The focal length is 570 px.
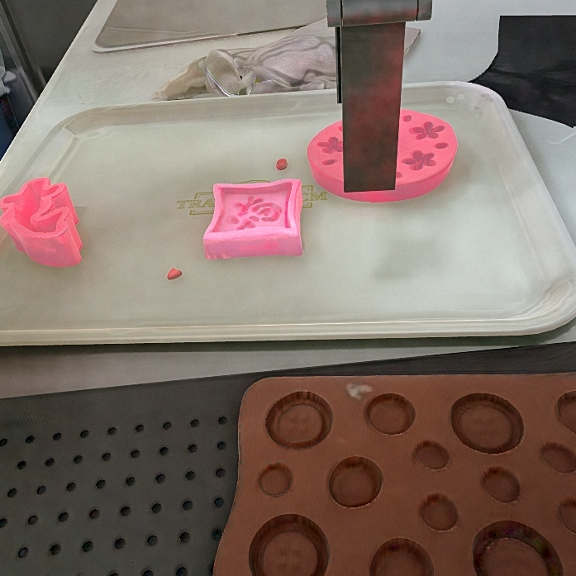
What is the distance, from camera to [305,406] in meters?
0.266

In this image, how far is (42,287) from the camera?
352mm

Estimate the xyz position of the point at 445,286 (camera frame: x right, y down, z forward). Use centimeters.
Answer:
(8.7, -0.1, 31.6)

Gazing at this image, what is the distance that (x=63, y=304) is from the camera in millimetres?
338

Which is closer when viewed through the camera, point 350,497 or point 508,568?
point 508,568

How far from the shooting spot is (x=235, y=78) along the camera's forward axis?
1.687 feet

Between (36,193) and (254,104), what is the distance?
19.5cm

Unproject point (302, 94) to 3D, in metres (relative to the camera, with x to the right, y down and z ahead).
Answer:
(0.013, -0.166, 0.481)

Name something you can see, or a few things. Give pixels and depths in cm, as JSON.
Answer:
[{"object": "crumpled cloth", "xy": [285, 65], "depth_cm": 49.0}, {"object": "black bag", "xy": [534, 51], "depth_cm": 52.4}, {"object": "pink square mould", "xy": [256, 216], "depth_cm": 36.2}, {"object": "brown round button mould", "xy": [357, 557], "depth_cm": 21.3}]

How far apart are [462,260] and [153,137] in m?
0.285

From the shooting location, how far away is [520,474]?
0.228 meters

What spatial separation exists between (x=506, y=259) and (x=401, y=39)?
173 mm

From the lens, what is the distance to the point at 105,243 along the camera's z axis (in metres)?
0.377

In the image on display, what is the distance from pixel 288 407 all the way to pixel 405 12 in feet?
0.574

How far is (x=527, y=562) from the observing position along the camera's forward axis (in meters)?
0.207

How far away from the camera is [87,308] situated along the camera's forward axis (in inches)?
13.13

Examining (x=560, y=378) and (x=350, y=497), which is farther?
(x=560, y=378)

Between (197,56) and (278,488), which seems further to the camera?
(197,56)
